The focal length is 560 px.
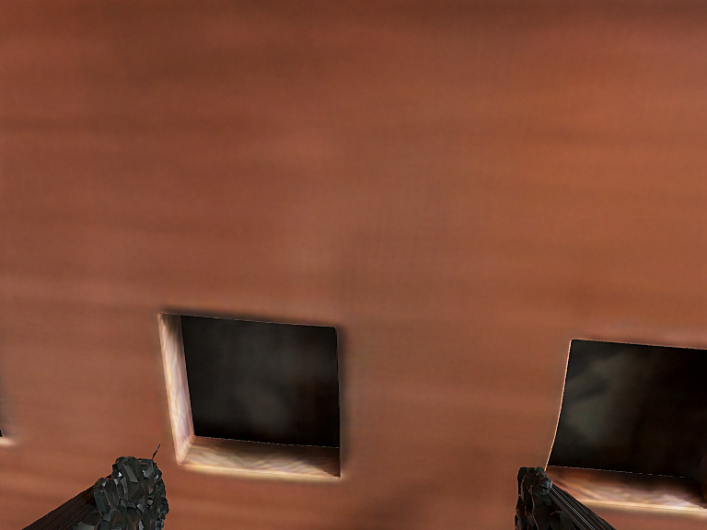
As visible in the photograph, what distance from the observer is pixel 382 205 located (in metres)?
0.089

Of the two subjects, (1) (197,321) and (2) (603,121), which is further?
(1) (197,321)

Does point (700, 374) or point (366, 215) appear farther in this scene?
point (700, 374)

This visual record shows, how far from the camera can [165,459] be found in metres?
0.116

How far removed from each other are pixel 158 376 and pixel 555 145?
0.082m

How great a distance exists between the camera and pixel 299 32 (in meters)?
0.080

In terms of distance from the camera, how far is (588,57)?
0.077 metres

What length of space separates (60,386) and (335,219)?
67 mm

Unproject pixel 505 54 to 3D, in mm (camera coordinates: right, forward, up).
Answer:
(21, 78, 29)

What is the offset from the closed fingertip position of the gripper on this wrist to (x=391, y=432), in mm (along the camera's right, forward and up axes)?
(10, 9, 8)

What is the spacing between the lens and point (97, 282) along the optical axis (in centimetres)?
10.1

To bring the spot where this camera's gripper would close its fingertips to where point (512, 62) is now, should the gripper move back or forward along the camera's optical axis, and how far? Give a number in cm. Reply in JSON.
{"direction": "back", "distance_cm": 1.9}

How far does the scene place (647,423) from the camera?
12.7cm

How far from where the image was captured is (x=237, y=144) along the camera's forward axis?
0.289ft

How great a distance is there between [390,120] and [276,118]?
1.7 cm

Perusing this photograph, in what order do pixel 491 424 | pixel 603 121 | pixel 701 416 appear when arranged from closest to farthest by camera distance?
1. pixel 603 121
2. pixel 491 424
3. pixel 701 416

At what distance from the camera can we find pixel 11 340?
10.9cm

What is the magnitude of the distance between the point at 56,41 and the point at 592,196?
8.4 cm

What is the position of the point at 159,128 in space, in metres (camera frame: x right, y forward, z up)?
(-0.031, 0.089, 0.022)

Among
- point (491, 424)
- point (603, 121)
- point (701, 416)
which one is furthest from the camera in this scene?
point (701, 416)

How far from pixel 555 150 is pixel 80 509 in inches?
3.25

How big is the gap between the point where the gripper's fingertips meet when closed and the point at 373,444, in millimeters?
14

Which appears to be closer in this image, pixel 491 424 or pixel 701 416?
pixel 491 424

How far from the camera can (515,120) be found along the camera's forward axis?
8.2 cm

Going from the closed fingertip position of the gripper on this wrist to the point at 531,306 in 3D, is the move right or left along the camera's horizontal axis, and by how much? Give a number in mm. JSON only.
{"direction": "right", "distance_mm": 32}

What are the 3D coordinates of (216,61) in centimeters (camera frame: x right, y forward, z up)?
(-2.0, 8.3, 3.0)
